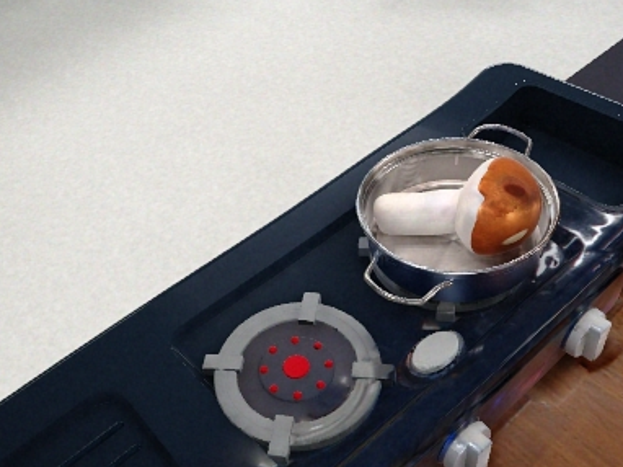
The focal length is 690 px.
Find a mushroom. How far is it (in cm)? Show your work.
Pixel: (504, 216)
Endpoints: (410, 235), (540, 191)
Size in the image = √((540 - 410)² + (235 - 191)²) = 137 px
Actual size ≈ 6.7 cm
Distance = focal length · actual size / size in the image = 690 · 6.7 / 137 = 33.7 cm
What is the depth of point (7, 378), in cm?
127.5
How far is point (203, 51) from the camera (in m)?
2.000
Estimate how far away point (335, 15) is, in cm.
203.0
